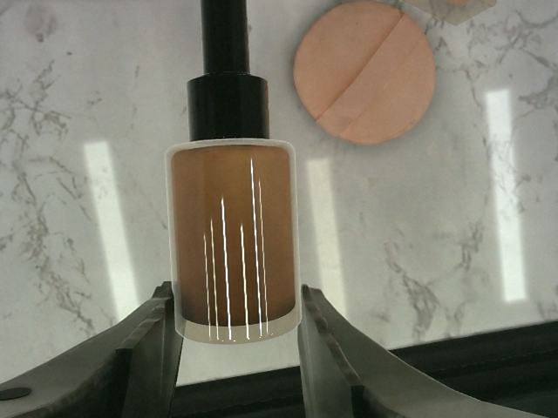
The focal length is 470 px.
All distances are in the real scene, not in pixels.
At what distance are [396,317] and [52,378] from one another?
0.592 ft

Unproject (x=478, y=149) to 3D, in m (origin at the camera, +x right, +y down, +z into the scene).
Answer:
(0.094, -0.028, 0.221)

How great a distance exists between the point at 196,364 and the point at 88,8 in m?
0.164

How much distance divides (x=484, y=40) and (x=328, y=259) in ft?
0.404

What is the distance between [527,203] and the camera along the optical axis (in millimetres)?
227

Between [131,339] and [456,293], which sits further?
[456,293]

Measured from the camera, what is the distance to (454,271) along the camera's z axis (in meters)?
0.228

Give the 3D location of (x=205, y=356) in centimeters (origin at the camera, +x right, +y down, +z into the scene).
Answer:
(-3.5, 6.9, 22.0)

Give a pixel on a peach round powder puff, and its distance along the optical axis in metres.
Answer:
(370, 90), 0.201 metres

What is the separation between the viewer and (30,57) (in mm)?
195

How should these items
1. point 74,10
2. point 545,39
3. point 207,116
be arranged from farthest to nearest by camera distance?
point 545,39, point 74,10, point 207,116

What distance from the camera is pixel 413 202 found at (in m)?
0.221

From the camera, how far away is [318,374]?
10.3 cm

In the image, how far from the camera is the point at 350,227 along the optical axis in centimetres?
21.9

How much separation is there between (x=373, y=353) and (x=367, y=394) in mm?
20

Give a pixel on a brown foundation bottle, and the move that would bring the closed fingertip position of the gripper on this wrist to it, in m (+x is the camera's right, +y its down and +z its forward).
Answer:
[234,286], offset (0.001, -0.002, -0.024)

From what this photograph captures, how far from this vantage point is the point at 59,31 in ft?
0.641

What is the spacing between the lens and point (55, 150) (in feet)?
0.660
